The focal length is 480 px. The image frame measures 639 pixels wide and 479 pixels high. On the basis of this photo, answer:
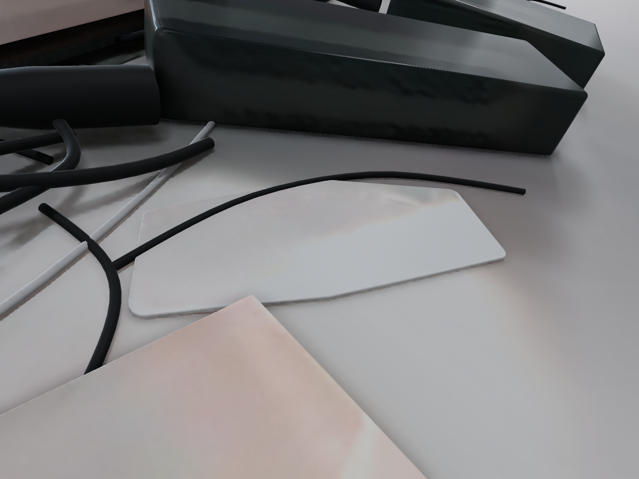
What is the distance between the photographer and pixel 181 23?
0.224 metres

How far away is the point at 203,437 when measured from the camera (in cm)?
11.4

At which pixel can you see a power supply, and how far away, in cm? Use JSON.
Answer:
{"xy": [427, 69], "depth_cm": 25.7}

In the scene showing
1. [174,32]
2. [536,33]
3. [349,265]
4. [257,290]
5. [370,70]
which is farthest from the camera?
[536,33]

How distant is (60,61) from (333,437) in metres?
0.264

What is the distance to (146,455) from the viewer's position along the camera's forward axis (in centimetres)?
10.8

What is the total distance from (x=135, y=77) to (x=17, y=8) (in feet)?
0.409

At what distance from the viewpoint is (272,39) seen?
0.774 feet

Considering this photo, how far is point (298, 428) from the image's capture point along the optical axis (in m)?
0.121

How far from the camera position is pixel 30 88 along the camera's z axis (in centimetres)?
18.8

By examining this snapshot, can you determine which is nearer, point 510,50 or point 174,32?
point 174,32

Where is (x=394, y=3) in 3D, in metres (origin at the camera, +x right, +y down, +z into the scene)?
(0.068, -0.214, 0.436)

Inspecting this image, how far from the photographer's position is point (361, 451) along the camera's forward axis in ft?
0.395

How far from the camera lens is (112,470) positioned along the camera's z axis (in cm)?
10.4

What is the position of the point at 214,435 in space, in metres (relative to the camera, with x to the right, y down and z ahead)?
(-0.025, 0.047, 0.115)

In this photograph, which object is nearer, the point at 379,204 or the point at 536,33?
the point at 379,204

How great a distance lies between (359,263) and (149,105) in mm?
117

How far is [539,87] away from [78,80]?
24.3 cm
